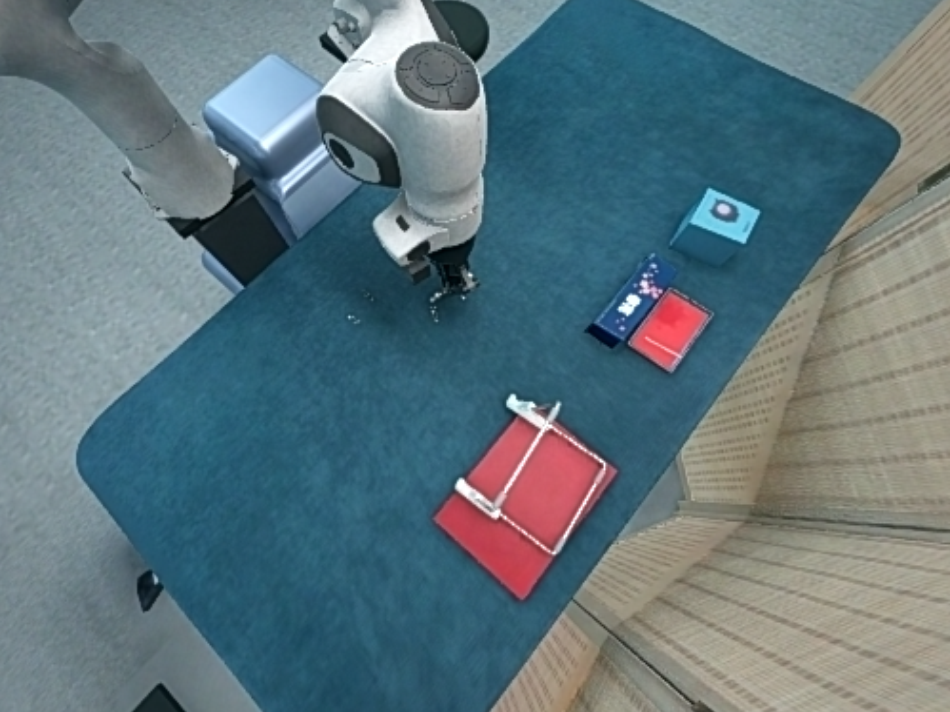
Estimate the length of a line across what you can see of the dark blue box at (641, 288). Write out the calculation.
Actual size ≈ 16.8 cm
Opposite edges: (600, 340), (665, 260)
Size in the image = sqrt((665 - 600)^2 + (340 - 260)^2) = 103 px
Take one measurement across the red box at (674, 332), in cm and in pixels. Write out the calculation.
Actual size ≈ 7.8 cm
Opposite edges: (648, 314), (690, 344)
Size in the image = sqrt((690 - 648)^2 + (344 - 314)^2) = 52 px
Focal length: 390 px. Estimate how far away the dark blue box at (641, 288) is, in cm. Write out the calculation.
Distance from the camera = focal length * actual size / size in the image = 390 * 16.8 / 103 = 63.6 cm
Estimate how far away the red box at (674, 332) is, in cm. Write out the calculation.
Distance from the camera = focal length * actual size / size in the image = 390 * 7.8 / 52 = 58.5 cm
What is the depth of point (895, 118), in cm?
105.3
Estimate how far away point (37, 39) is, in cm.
43.5
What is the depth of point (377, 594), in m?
0.54
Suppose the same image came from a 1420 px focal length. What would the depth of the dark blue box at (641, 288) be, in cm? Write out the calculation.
Distance from the camera = focal length * actual size / size in the image = 1420 * 16.8 / 103 = 231.6 cm
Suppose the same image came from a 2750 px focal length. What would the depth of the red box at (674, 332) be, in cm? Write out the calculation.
Distance from the camera = focal length * actual size / size in the image = 2750 * 7.8 / 52 = 412.5 cm
